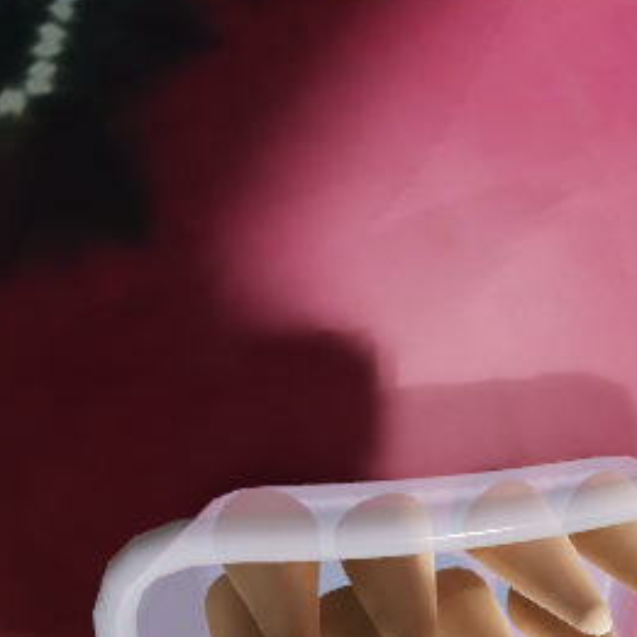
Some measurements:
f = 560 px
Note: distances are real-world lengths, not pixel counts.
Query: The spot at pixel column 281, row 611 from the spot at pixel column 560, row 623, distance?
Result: They're about 5.2 cm apart.
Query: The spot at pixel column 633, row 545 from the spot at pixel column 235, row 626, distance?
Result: They're about 6.9 cm apart.
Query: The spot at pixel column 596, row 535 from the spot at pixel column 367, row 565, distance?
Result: They're about 4.3 cm apart.
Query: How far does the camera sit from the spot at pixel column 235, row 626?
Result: Approximately 8.6 cm.
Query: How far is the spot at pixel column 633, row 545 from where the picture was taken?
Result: Close to 8.0 cm.
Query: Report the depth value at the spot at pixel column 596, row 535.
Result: I'd estimate 8.8 cm.
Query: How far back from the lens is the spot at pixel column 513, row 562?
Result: The camera is 8.2 cm from the spot at pixel column 513, row 562.
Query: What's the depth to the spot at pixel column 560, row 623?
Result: 8.4 cm, roughly.
